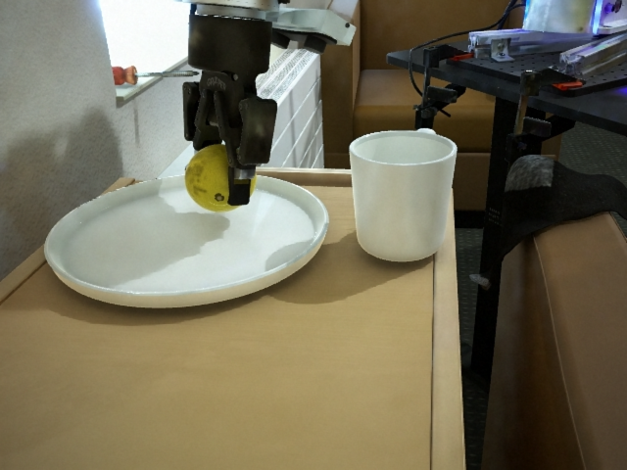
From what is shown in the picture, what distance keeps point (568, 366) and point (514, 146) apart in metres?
0.615

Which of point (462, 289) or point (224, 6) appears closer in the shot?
point (224, 6)

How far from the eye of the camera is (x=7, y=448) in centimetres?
40.3

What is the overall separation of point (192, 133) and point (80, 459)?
0.365 meters

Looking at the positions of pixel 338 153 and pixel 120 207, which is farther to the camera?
pixel 338 153

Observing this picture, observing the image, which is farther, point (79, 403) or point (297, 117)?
point (297, 117)

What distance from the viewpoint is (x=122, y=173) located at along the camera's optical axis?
3.360ft

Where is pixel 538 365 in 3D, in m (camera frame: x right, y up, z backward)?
(0.199, -0.116, -0.588)

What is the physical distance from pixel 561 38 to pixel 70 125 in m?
0.915

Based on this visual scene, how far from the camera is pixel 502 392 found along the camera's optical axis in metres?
0.861

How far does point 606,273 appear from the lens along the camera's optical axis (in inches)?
24.74

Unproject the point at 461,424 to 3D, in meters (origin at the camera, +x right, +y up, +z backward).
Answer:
(0.090, -0.115, -0.404)

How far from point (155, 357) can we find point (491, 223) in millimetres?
961

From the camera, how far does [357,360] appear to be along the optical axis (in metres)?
0.469

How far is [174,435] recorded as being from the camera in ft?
1.341

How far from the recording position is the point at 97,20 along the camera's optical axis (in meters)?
0.929

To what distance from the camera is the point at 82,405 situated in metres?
0.436
